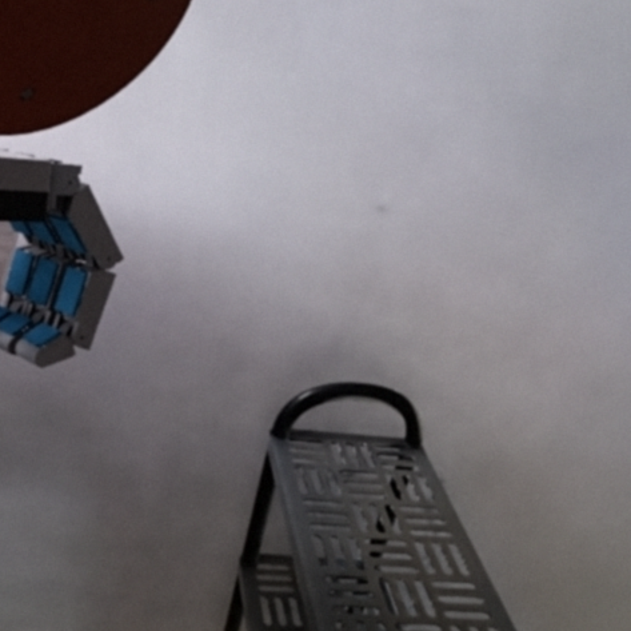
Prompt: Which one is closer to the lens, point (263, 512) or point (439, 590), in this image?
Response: point (439, 590)

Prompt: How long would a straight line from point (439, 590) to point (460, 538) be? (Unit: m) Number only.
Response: 0.095

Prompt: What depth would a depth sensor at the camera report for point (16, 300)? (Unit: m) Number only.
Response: 0.581

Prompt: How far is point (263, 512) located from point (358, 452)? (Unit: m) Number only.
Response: 0.154

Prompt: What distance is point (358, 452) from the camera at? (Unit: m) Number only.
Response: 1.015

